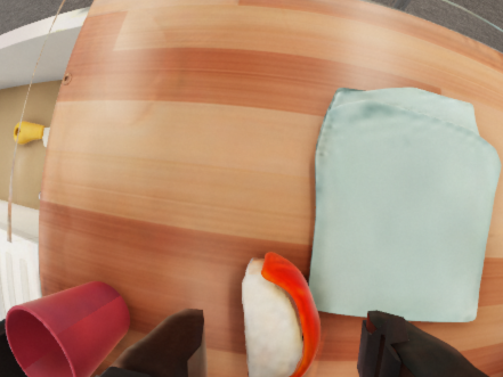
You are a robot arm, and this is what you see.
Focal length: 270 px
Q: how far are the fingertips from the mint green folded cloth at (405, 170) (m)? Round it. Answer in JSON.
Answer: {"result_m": 0.09}
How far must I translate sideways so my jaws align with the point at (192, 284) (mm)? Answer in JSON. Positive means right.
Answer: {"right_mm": -42}
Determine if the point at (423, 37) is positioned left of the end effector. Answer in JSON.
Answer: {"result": false}
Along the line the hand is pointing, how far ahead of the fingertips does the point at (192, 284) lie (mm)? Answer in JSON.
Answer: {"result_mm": 36}
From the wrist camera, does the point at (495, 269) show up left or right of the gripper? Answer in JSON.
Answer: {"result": "right"}
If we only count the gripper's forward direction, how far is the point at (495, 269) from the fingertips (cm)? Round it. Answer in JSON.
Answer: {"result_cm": 4}
